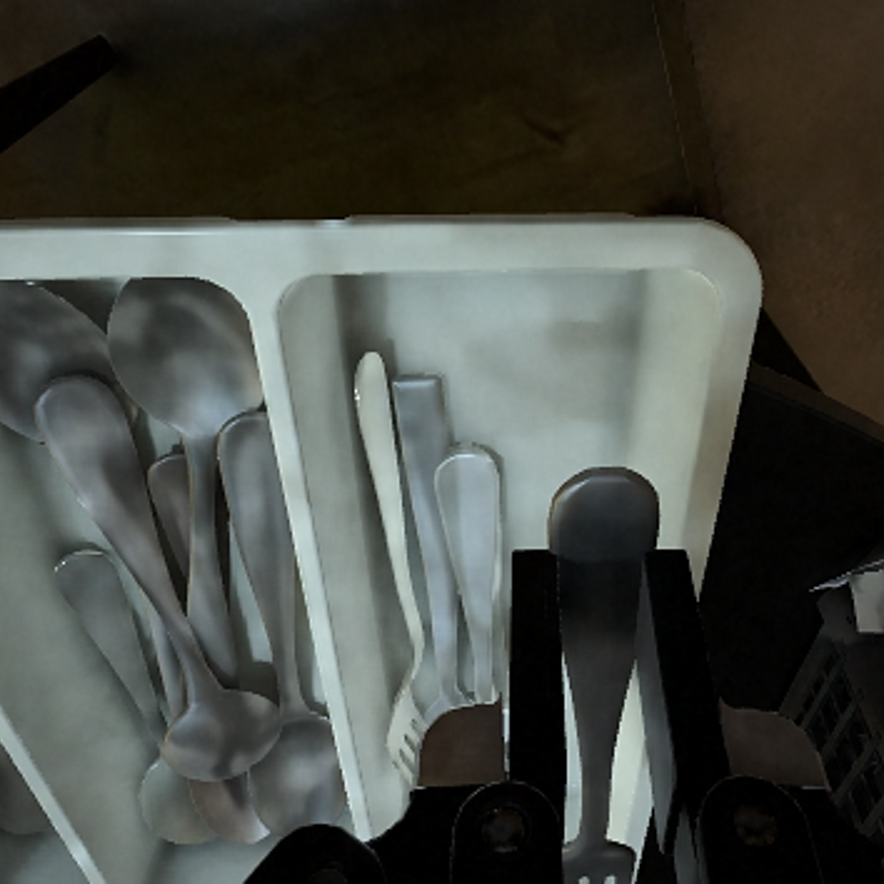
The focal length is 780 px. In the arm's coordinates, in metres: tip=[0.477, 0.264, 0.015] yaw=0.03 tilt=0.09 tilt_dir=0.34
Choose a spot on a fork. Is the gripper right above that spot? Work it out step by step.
Fork: at (383, 458)
Spot straight below the gripper: (538, 318)
Offset right in the picture ≈ -0.043 m
Offset up in the picture ≈ -0.032 m
Picture right, in the arm's axes = (cos(yaw), sin(yaw)) = (cos(0.03), sin(0.03)) = (1.000, 0.030)
Picture up, in the arm's axes = (-sin(yaw), cos(yaw)) = (-0.030, 1.000)
Move = offset right × picture right + offset up × picture up = -0.043 × (1.000, 0.030) + (-0.032) × (-0.030, 1.000) = (-0.042, -0.033) m
Goal = tip + move = (0.477, 0.264) + (-0.042, -0.033) = (0.435, 0.231) m
Length of the move = √((-0.042)² + (-0.033)²) = 0.053 m
Lined up (within 0.02 m)? 0.053 ≥ 0.02, so no
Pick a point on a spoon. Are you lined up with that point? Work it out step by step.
Spoon: at (76, 440)
Spot straight below the gripper: (538, 318)
Offset right in the picture ≈ -0.120 m
Offset up in the picture ≈ -0.024 m
Picture right, in the arm's axes = (cos(yaw), sin(yaw)) = (cos(0.03), sin(0.03)) = (1.000, 0.030)
Picture up, in the arm's axes = (-sin(yaw), cos(yaw)) = (-0.030, 1.000)
Move = offset right × picture right + offset up × picture up = -0.120 × (1.000, 0.030) + (-0.024) × (-0.030, 1.000) = (-0.119, -0.028) m
Goal = tip + move = (0.477, 0.264) + (-0.119, -0.028) = (0.358, 0.236) m
Length of the move = √((-0.119)² + (-0.028)²) = 0.122 m
Lined up (within 0.02 m)? 0.122 ≥ 0.02, so no
